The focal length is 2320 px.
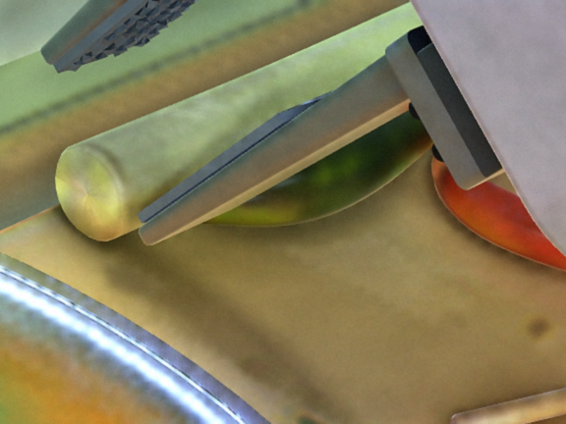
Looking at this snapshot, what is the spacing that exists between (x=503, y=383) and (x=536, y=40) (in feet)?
0.441

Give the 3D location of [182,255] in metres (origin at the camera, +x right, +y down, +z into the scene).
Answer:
(-0.021, 0.009, 0.479)

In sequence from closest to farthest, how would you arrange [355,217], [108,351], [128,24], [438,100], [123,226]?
[108,351] → [438,100] → [128,24] → [123,226] → [355,217]

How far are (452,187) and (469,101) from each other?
0.467 ft

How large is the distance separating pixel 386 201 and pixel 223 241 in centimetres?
4.5

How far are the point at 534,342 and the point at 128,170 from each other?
0.093 metres

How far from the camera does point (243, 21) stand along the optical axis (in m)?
0.520

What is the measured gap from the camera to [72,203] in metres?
0.474

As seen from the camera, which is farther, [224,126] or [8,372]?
[224,126]

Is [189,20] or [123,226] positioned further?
[189,20]

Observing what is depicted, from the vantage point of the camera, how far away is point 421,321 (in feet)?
1.581

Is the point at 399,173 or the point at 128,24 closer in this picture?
the point at 128,24

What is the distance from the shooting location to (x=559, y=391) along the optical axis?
0.468 meters

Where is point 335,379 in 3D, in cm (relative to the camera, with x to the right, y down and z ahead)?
(1.0, 3.3, 46.1)

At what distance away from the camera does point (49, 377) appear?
0.349m

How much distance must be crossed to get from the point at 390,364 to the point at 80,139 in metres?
0.083

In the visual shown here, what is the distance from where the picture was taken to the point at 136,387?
343 mm

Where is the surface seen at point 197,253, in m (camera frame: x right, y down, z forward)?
(-0.018, 0.009, 0.481)

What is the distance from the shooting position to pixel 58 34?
1.468 feet

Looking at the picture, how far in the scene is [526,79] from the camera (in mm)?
357

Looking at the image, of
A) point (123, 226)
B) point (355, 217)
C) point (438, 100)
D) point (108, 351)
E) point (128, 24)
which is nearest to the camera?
point (108, 351)

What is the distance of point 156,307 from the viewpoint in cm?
46.4
